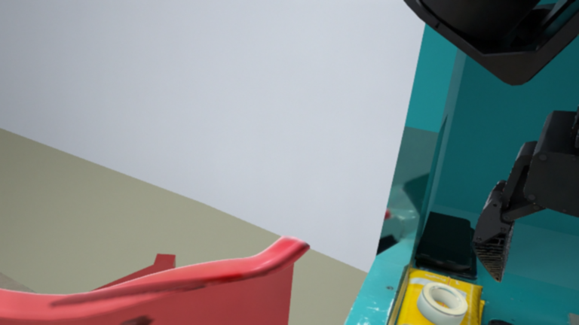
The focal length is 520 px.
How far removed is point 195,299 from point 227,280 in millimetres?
68

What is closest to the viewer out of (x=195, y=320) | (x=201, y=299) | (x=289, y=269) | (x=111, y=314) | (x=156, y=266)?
(x=111, y=314)

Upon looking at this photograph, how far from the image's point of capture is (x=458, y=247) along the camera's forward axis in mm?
713

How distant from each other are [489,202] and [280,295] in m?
0.39

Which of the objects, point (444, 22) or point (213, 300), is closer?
point (444, 22)

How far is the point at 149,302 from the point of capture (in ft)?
1.85

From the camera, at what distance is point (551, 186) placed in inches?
13.69

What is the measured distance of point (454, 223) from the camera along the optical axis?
0.78 meters

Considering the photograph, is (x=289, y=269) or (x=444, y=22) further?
(x=289, y=269)

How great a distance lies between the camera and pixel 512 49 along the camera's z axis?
30.2cm

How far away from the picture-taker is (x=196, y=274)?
550mm

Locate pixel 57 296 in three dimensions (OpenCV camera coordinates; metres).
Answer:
(-0.238, 0.138, 0.536)

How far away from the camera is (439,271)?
2.177 ft

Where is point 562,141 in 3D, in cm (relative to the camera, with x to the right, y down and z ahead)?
(17.8, -1.4, 34.0)

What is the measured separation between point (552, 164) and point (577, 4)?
105 mm

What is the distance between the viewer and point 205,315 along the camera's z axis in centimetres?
64.1

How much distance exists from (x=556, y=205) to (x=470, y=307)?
260 millimetres
